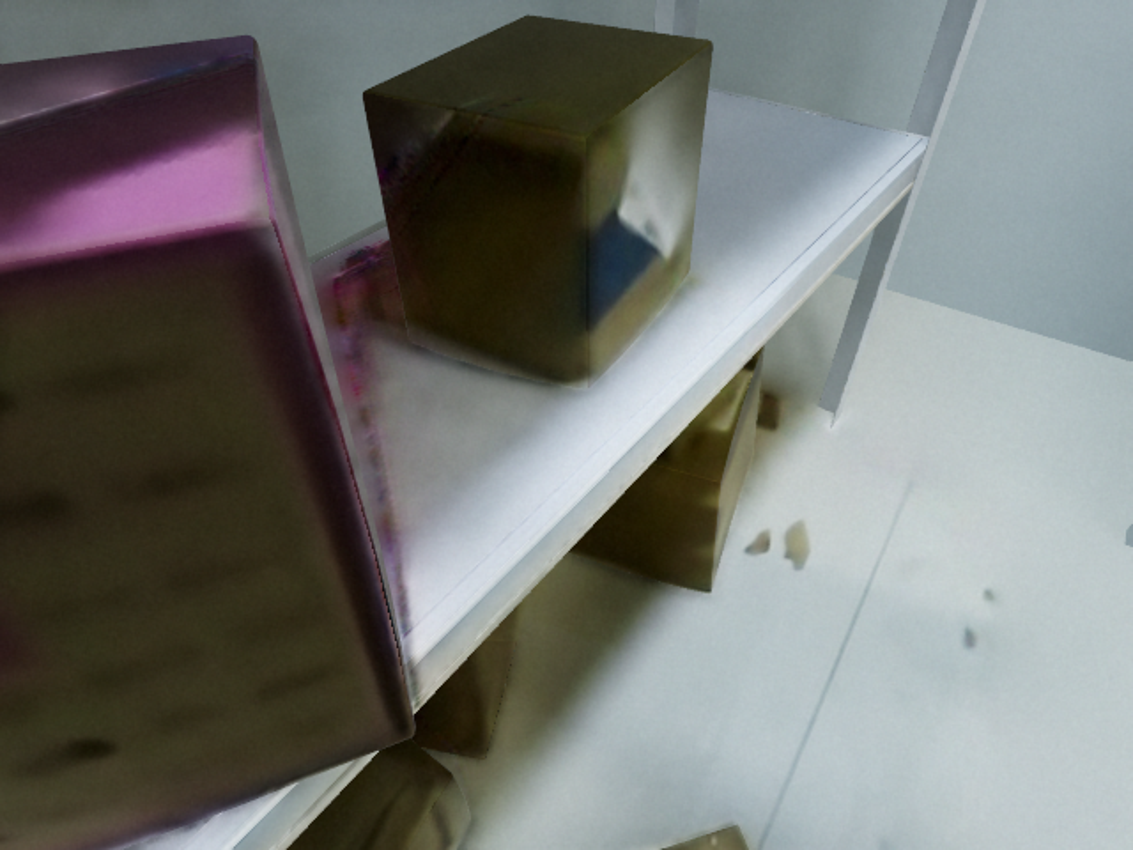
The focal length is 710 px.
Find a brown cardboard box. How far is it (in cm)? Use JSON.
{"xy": [565, 227], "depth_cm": 41.5}
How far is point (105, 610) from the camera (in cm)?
21.3
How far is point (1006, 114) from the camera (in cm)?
113.5
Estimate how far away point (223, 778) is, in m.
0.290
